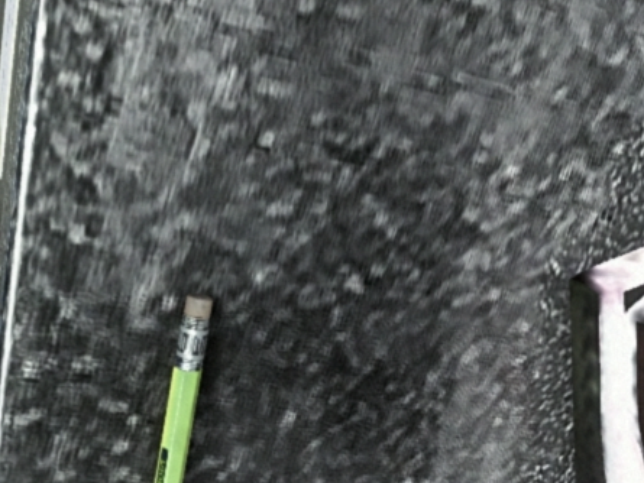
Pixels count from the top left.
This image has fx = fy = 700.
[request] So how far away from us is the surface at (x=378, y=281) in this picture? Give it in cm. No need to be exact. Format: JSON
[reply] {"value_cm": 21}
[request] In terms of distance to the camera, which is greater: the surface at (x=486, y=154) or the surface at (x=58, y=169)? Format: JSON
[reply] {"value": "surface at (x=486, y=154)"}
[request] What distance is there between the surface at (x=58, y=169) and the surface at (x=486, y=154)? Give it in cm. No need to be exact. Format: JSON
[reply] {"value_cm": 12}
